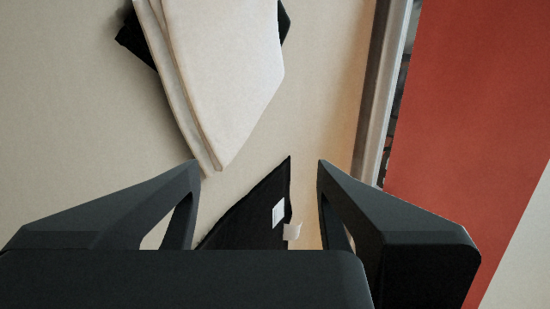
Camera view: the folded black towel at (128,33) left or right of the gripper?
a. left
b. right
a
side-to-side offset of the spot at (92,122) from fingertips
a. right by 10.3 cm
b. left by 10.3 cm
b
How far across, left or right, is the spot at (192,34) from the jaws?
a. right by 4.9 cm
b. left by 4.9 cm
b
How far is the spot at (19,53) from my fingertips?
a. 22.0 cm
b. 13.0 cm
b
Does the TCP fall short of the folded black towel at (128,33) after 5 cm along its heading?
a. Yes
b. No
a
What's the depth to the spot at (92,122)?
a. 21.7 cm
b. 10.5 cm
a
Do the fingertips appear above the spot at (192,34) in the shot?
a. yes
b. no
b
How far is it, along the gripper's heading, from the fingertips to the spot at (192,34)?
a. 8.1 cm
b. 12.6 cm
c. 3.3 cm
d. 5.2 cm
b
